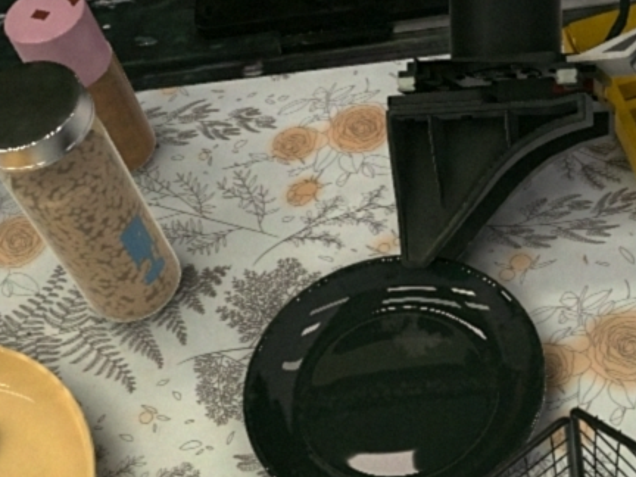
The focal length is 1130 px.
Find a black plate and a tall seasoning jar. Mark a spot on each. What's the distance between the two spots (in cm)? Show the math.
Black plate: at (433, 414), depth: about 56.5 cm
Tall seasoning jar: at (100, 242), depth: about 57.1 cm
Difference across the image: about 18.9 cm
Depth difference = 57.1 - 56.5 = 0.6 cm
Straight-line distance = sqrt(difference across the image^2 + depth difference^2) = sqrt(18.9^2 + 0.6^2) = 18.9 cm
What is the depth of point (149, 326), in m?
0.629
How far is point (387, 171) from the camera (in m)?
0.665
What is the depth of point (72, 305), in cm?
64.5
